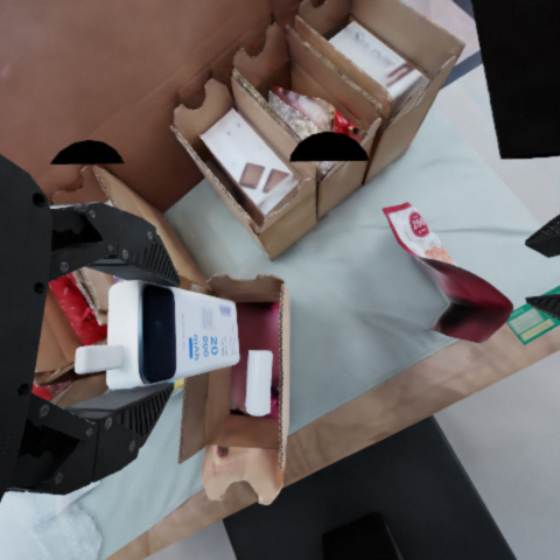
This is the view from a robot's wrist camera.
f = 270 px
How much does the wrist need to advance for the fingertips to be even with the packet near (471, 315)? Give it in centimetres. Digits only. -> 21
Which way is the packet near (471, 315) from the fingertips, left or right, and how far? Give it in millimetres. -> right 347
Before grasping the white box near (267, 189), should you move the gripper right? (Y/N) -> Y
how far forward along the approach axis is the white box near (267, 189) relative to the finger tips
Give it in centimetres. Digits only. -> 18
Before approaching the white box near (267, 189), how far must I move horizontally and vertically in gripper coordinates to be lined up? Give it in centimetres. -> right 7, up 21
